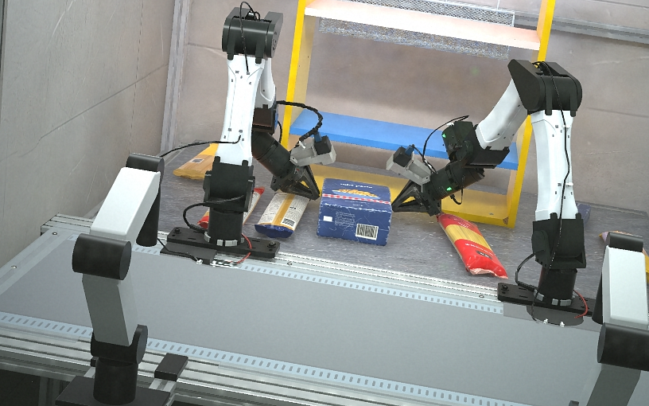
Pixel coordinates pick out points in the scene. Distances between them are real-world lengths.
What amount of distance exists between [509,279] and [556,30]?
2.590 feet

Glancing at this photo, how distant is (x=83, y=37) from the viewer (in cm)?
222.1

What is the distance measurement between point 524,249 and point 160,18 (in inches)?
39.02

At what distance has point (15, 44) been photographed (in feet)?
6.221

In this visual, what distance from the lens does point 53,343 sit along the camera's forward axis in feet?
5.574

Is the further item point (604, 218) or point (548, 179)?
point (604, 218)

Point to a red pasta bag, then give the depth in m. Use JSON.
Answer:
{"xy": [475, 249], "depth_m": 2.288}

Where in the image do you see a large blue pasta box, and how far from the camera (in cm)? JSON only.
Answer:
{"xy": [359, 208], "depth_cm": 231.0}

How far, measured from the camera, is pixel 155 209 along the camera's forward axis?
1.558 metres

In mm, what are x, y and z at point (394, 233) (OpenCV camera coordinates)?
(143, 62, 2426)

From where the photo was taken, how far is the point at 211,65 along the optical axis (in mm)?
2908

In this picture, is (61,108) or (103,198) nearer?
(61,108)

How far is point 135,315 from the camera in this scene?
4.916ft

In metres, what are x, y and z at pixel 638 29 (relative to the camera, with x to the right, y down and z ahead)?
(0.722, -0.400, 2.727)

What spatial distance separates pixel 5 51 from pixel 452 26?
1025 millimetres

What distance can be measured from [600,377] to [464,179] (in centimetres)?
106.2

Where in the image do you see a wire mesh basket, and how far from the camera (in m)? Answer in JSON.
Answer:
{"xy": [339, 30], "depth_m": 2.783}

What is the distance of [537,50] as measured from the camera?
8.283ft

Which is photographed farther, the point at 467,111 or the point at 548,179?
the point at 467,111

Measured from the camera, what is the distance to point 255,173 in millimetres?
2728
